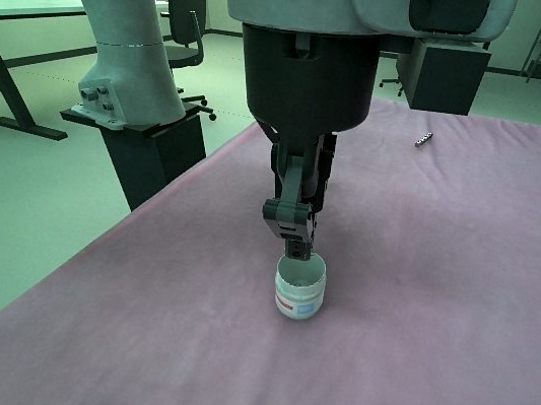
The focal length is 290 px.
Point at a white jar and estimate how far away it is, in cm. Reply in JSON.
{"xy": [307, 276], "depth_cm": 31.0}
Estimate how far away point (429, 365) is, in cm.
25.3
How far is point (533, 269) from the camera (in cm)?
35.5
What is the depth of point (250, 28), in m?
0.138
